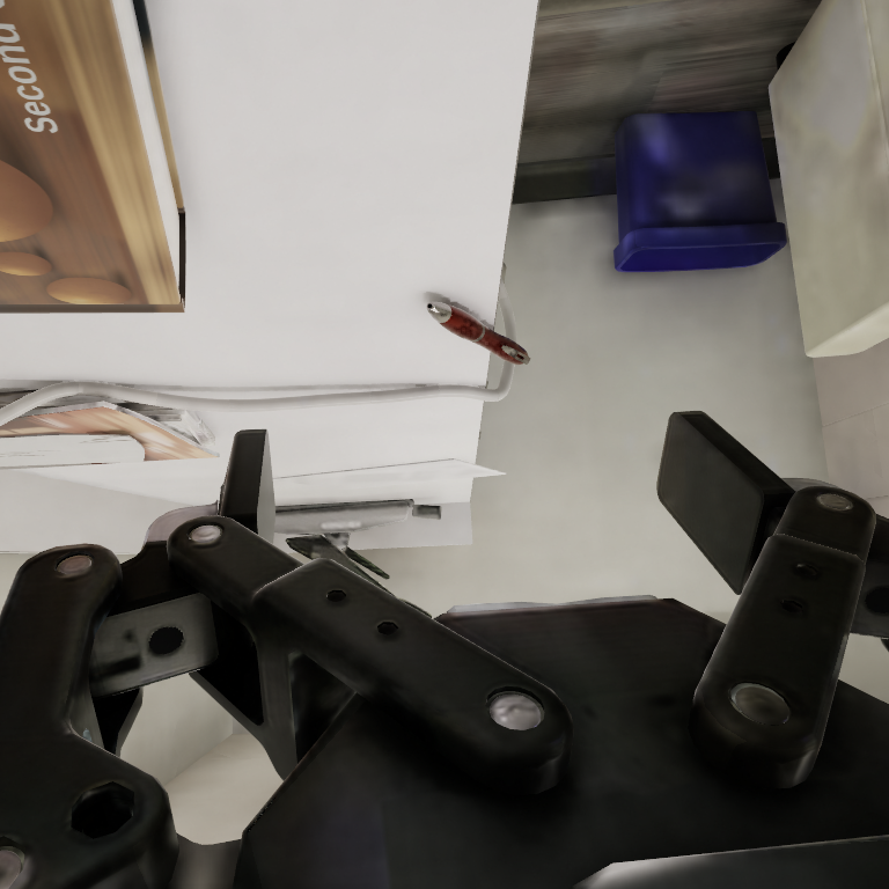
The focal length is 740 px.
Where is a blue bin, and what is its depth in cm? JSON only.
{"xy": [666, 196], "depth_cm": 167.8}
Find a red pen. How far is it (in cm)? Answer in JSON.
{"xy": [445, 311], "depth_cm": 37.3}
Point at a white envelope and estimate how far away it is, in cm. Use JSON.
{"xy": [92, 453], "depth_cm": 64.8}
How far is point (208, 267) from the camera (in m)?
0.329
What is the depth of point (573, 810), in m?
0.072
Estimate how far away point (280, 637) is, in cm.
9.4
